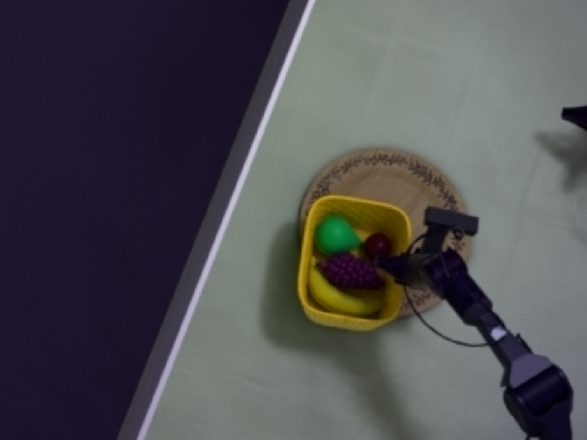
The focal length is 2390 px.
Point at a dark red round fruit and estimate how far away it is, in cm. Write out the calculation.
Pixel: (371, 248)
Edges: (363, 251), (390, 240)
Apparent span = sqrt((390 - 363)^2 + (251 - 240)^2) = 29 px
Physical span: about 5.1 cm
Depth = focal length * physical span / apparent span = 2390 * 5.1 / 29 = 420.3 cm
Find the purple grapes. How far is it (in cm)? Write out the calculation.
Pixel: (361, 275)
Edges: (349, 288), (352, 254)
Apparent span = sqrt((352 - 349)^2 + (288 - 254)^2) = 34 px
Physical span: about 5.9 cm
Depth = focal length * physical span / apparent span = 2390 * 5.9 / 34 = 414.7 cm
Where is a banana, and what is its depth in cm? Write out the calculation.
Pixel: (349, 302)
Edges: (308, 275), (369, 313)
Apparent span = sqrt((369 - 308)^2 + (313 - 275)^2) = 72 px
Physical span: about 12.5 cm
Depth = focal length * physical span / apparent span = 2390 * 12.5 / 72 = 414.9 cm
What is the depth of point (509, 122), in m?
4.364
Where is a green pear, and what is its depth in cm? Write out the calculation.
Pixel: (332, 228)
Edges: (321, 221), (347, 251)
Apparent span = sqrt((347 - 321)^2 + (251 - 221)^2) = 40 px
Physical span: about 7.1 cm
Depth = focal length * physical span / apparent span = 2390 * 7.1 / 40 = 424.2 cm
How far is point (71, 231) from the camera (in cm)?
492.8
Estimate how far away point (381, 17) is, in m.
4.382
